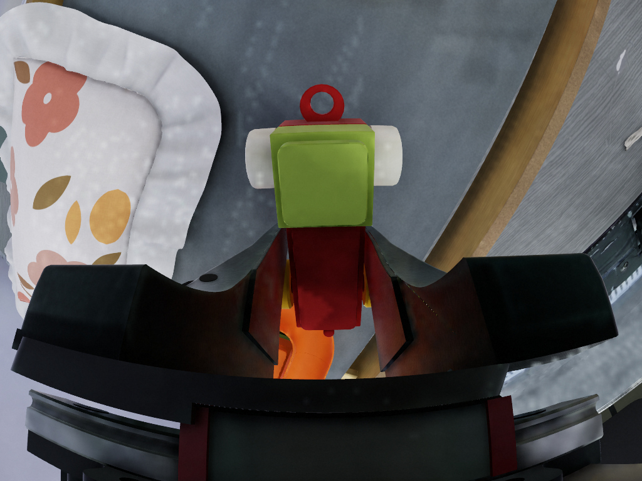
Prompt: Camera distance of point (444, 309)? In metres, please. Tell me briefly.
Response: The camera depth at point (444, 309) is 0.042 m.

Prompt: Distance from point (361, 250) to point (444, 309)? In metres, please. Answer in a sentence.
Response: Measured in 3D, the distance from point (444, 309) to point (361, 250) is 0.087 m.

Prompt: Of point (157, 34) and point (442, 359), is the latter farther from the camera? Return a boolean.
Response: false

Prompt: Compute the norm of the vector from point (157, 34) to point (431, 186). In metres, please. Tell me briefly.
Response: The 3D distance between point (157, 34) and point (431, 186) comes to 0.202 m.

